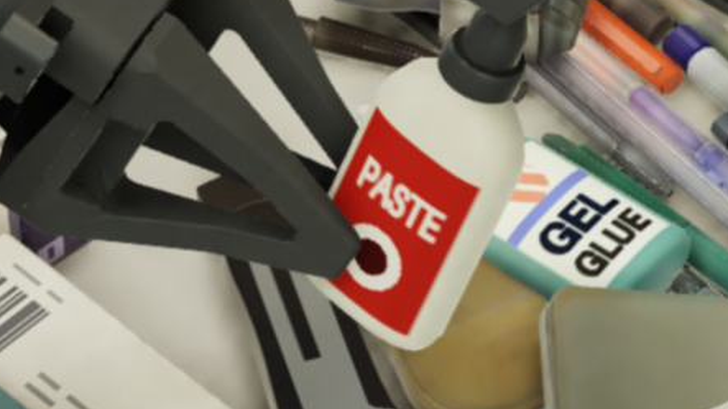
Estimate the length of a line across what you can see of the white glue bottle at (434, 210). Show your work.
Physical span ≈ 4.2 cm
Endpoints: (342, 164), (489, 238)
Span in the image = √((489 − 342)² + (238 − 164)²) = 165 px
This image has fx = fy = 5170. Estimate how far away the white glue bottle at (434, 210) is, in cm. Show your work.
Distance = focal length × physical span ÷ span in the image = 5170 × 4.2 ÷ 165 = 131.6 cm
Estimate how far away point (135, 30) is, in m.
1.253
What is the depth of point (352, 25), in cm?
156.2
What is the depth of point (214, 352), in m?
1.486
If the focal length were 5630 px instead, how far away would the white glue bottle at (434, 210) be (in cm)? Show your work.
Distance = focal length × physical span ÷ span in the image = 5630 × 4.2 ÷ 165 = 143.3 cm
